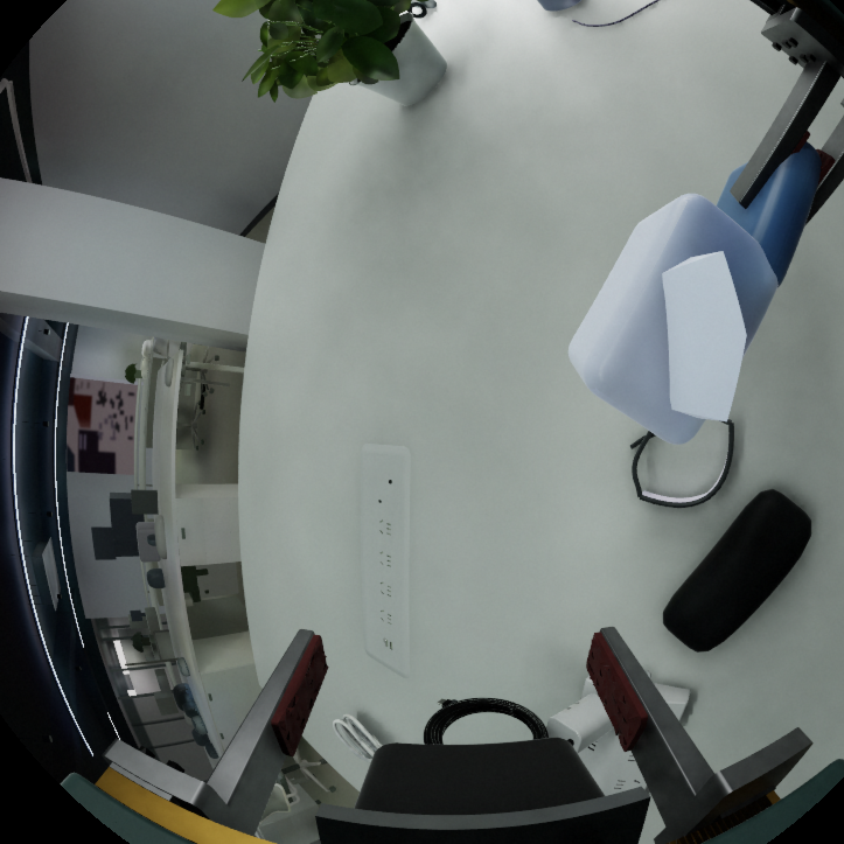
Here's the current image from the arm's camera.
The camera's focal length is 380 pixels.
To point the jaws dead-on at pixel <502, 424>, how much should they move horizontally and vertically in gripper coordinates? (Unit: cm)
right: 4.8 centimetres, up: 4.0 centimetres
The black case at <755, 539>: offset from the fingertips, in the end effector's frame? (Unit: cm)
right: 19.4 centimetres, down: 1.4 centimetres, forward: 7.4 centimetres
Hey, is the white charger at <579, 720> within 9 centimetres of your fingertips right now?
no
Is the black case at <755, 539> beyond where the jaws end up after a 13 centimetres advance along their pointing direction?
no
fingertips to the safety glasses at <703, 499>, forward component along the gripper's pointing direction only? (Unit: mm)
112 millimetres
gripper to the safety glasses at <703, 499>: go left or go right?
right
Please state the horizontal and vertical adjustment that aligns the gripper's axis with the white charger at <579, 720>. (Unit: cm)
right: 9.6 centimetres, down: 16.7 centimetres
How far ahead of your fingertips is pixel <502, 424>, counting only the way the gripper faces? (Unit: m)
0.258 metres
